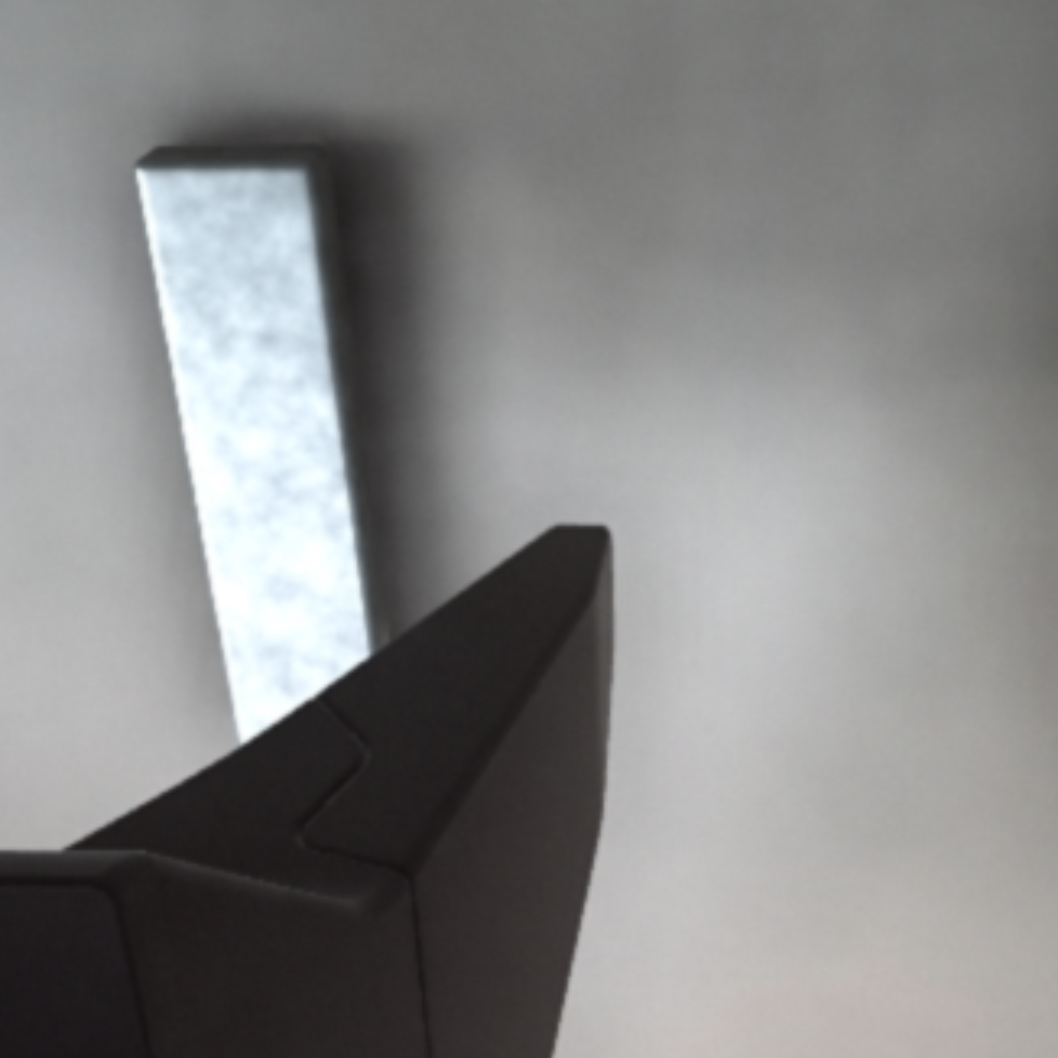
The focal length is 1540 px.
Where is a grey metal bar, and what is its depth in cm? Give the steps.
Position in the image: (241, 417)
Edges: (185, 448), (362, 416)
Size in the image = sqrt((362 - 185)^2 + (448 - 416)^2) = 180 px
Actual size ≈ 1.5 cm
Distance = focal length * actual size / size in the image = 1540 * 1.5 / 180 = 12.8 cm
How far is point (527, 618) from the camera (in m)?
0.09
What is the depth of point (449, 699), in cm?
7.8
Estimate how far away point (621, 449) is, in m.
0.13
